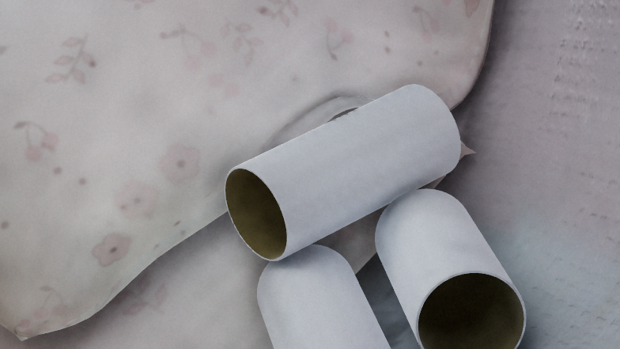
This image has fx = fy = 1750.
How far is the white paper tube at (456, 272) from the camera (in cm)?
71.0
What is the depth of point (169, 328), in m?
0.765
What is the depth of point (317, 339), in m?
0.683
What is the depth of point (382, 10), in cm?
80.4
